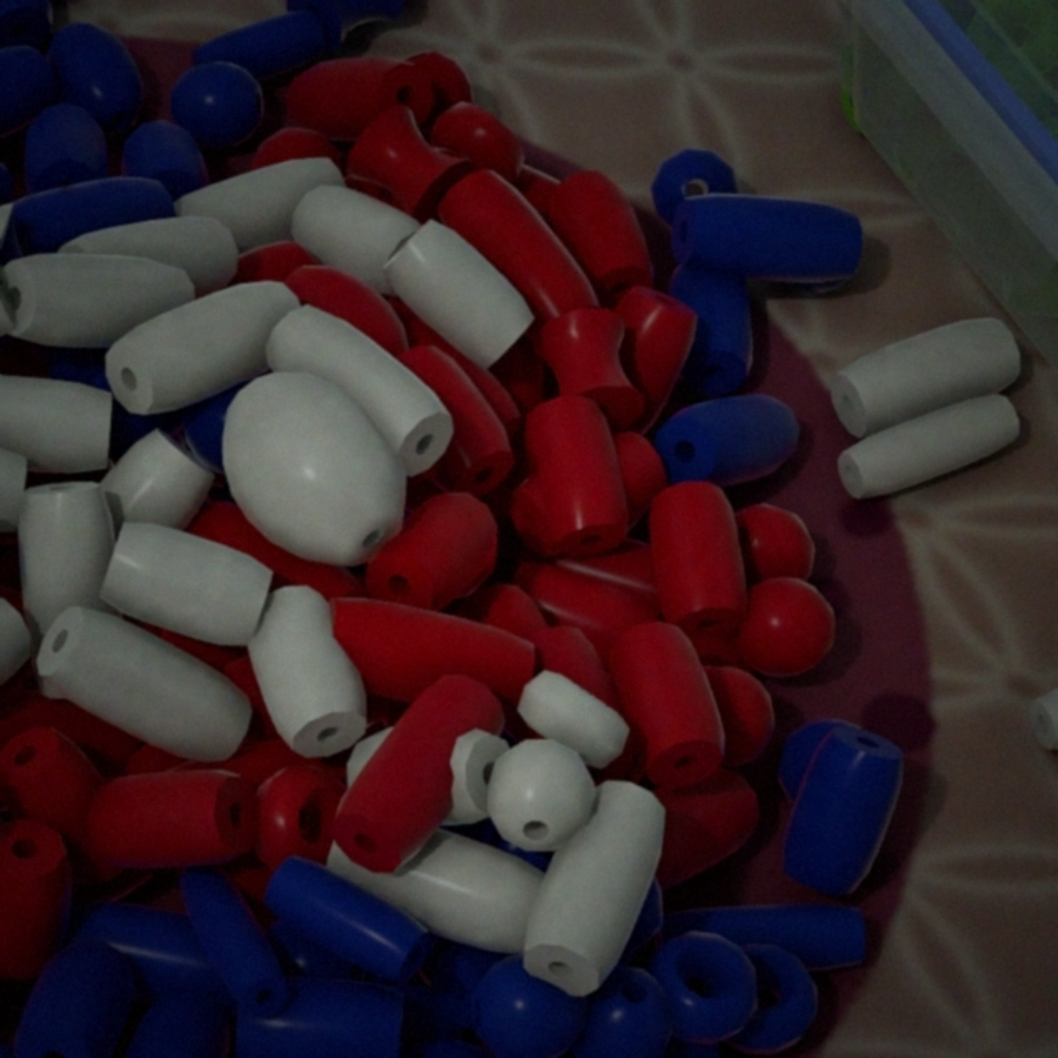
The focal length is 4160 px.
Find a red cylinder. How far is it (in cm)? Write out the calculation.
Location: (678, 710)
Endpoints: (639, 624), (693, 785)
Apparent size = sqrt((693 - 639)**2 + (785 - 624)**2) = 170 px
Actual size ~ 2.6 cm
Depth = focal length * actual size / apparent size = 4160 * 2.6 / 170 = 63.6 cm
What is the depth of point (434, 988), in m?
0.63
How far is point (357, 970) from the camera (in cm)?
62.1
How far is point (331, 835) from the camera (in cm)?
62.5
